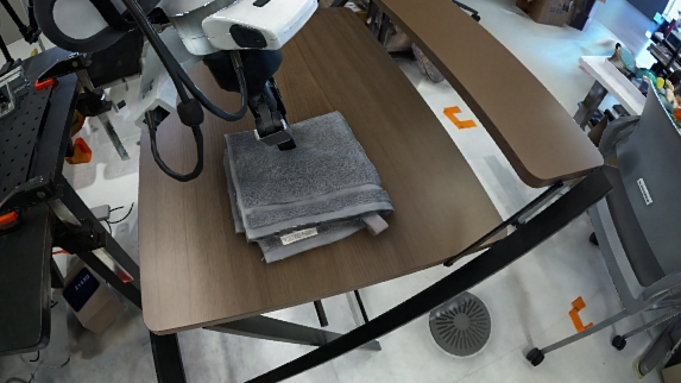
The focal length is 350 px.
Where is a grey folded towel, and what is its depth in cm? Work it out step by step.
Pixel: (342, 200)
Edge pixels: (230, 203), (373, 166)
Size in pixels = sqrt((373 - 230)^2 + (203 - 166)^2) = 148 px
Physical size: about 17.6 cm
Distance from the camera = focal length * physical size / size in pixels = 350 * 17.6 / 148 = 41.6 cm
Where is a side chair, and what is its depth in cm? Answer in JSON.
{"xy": [655, 207], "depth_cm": 56.5}
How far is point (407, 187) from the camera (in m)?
0.439
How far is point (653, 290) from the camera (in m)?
0.546
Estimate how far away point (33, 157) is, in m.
0.357
